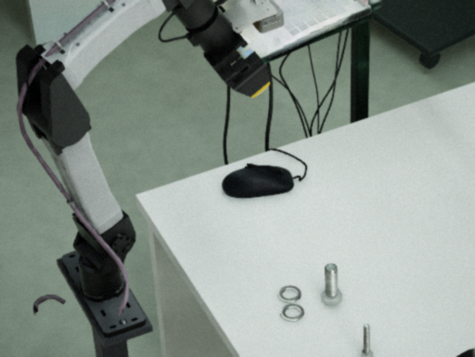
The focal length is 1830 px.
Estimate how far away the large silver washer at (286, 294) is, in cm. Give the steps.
True size: about 3.7 cm
Edges: (277, 294), (301, 294)
Apparent size = 301 - 277 = 24 px
Distance from the camera = focal length * true size / apparent size = 1830 * 3.7 / 24 = 282.1 cm
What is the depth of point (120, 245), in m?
2.753
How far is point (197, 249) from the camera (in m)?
2.917
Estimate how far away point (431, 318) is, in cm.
276.7
